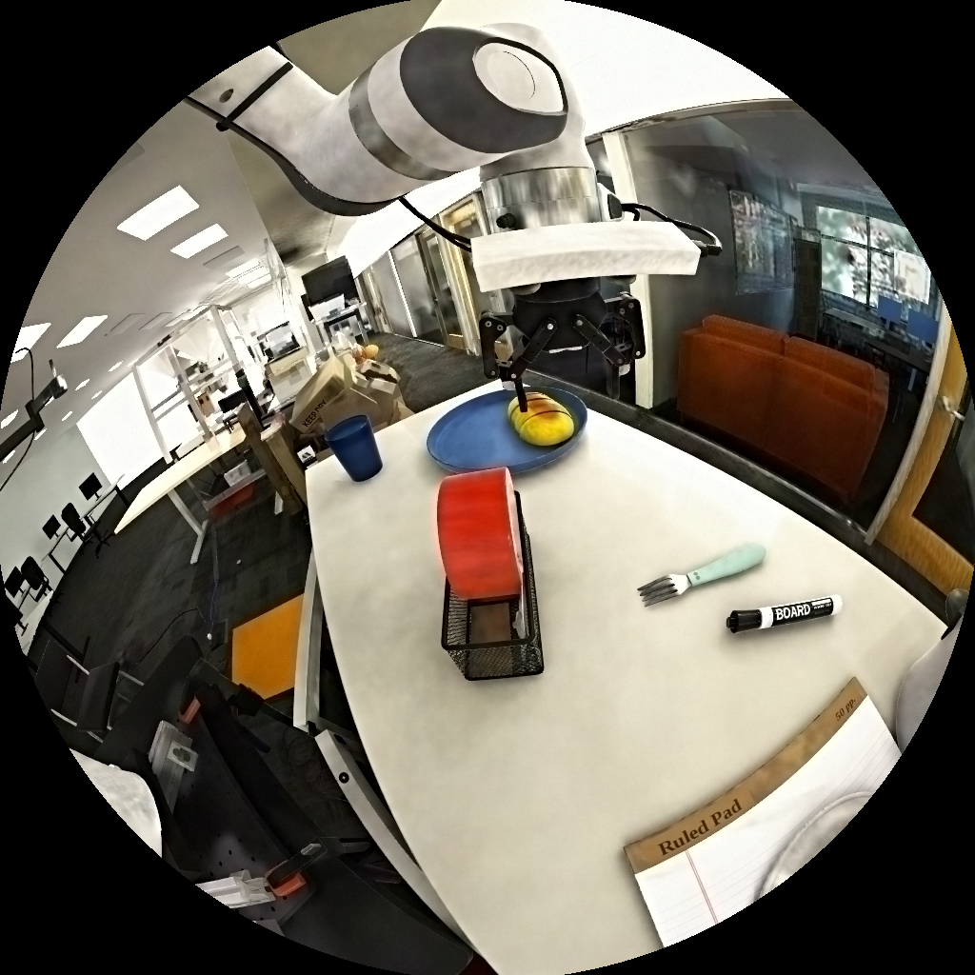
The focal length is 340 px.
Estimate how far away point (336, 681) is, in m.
0.396
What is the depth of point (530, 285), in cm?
17.5
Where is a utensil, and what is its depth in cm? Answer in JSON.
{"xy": [750, 556], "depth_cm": 23.7}
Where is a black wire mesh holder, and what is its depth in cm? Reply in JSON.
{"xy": [528, 578], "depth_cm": 22.7}
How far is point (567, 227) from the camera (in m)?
0.155
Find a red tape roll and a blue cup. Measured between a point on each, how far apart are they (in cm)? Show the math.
Red tape roll: at (492, 549), depth ≈ 21.7 cm
Blue cup: at (362, 444), depth ≈ 46.5 cm
Difference across the image ≈ 21.1 cm
Depth difference = 46.5 − 21.7 = 24.8 cm
Distance = √(difference across the image² + depth difference²) = √(21.1² + 24.8²) = 32.6 cm
